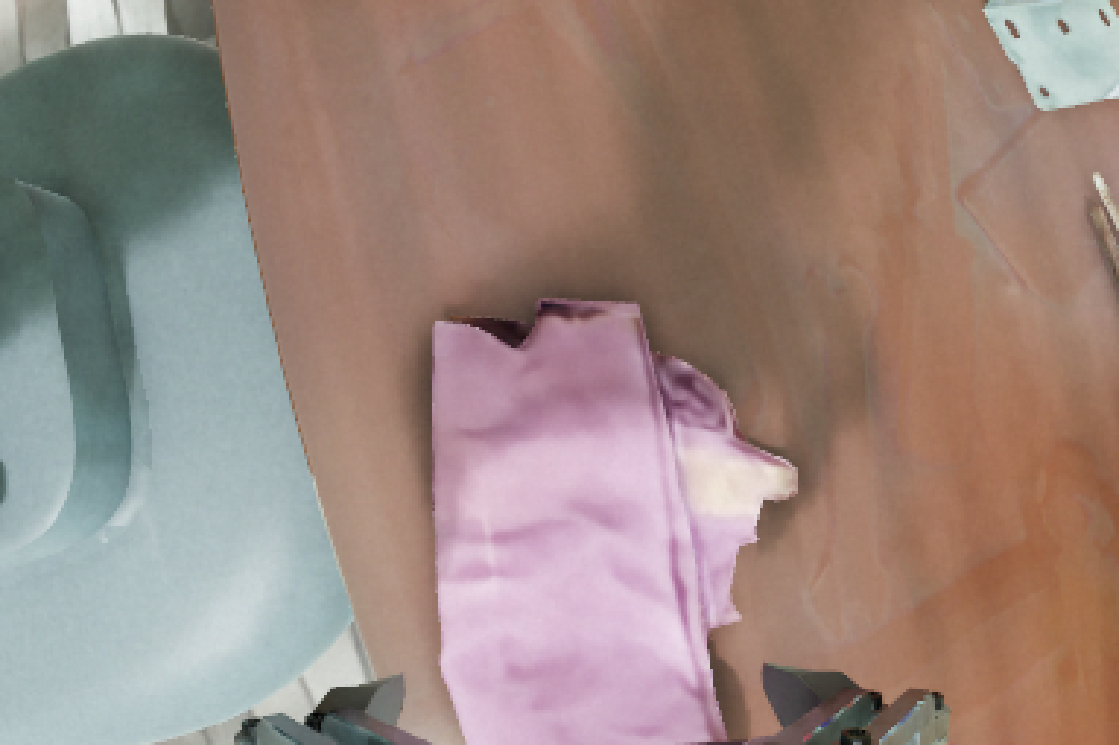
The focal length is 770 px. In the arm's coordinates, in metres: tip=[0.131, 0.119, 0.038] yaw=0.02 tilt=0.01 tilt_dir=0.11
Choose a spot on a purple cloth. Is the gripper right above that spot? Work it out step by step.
Purple cloth: pixel (539, 495)
Spot straight below the gripper: (578, 653)
Gap right in the image ≈ -0.011 m
Gap up in the image ≈ 0.051 m
Image right, in the arm's axes = (cos(yaw), sin(yaw)) = (cos(0.02), sin(0.02)) = (1.000, 0.020)
Image up, in the arm's axes = (-sin(yaw), cos(yaw)) = (-0.020, 1.000)
Move = gap right × image right + gap up × image up = -0.011 × (1.000, 0.020) + 0.051 × (-0.020, 1.000) = (-0.012, 0.051) m
New position = tip + move = (0.131, 0.119) + (-0.012, 0.051) = (0.119, 0.170) m
Length of the move = √((-0.012)² + 0.051²) = 0.052 m
Lined up (within 0.02 m)? 0.052 ≥ 0.02, so no
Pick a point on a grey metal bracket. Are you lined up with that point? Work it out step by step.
Grey metal bracket: pixel (1044, 51)
Spot straight below the gripper: (578, 653)
Gap right in the image ≈ 0.208 m
Gap up in the image ≈ 0.235 m
Image right, in the arm's axes = (cos(yaw), sin(yaw)) = (cos(0.02), sin(0.02)) = (1.000, 0.020)
Image up, in the arm's axes = (-sin(yaw), cos(yaw)) = (-0.020, 1.000)
Move = gap right × image right + gap up × image up = 0.208 × (1.000, 0.020) + 0.235 × (-0.020, 1.000) = (0.203, 0.239) m
New position = tip + move = (0.131, 0.119) + (0.203, 0.239) = (0.334, 0.358) m
Length of the move = √(0.203² + 0.239²) = 0.314 m
Lined up (within 0.02 m)? 0.314 ≥ 0.02, so no
